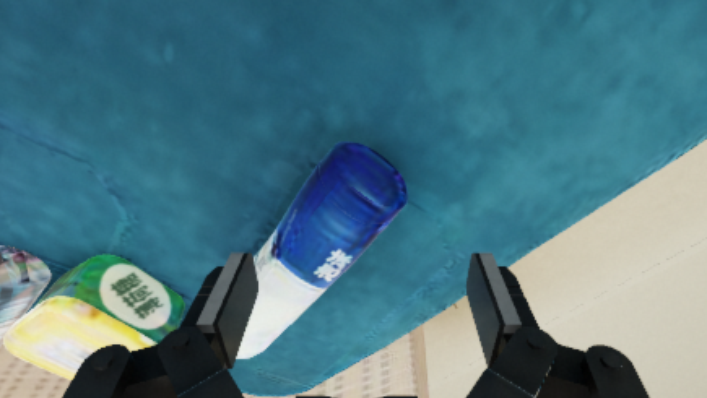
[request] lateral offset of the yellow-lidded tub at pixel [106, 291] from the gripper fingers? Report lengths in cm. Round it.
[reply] From here, 17 centimeters to the left.
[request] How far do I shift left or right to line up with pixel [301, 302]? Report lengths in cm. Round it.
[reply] Just about 4 centimeters to the left.
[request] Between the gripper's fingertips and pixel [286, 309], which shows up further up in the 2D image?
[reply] In the 2D image, the gripper's fingertips appear further up.
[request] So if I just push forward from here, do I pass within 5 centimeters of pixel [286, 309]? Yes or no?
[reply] no
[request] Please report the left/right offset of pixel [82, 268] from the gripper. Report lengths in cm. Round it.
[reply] 19 centimeters to the left, more or less.
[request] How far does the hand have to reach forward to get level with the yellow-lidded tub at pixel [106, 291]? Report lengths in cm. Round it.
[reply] 6 centimeters from the fingertips.
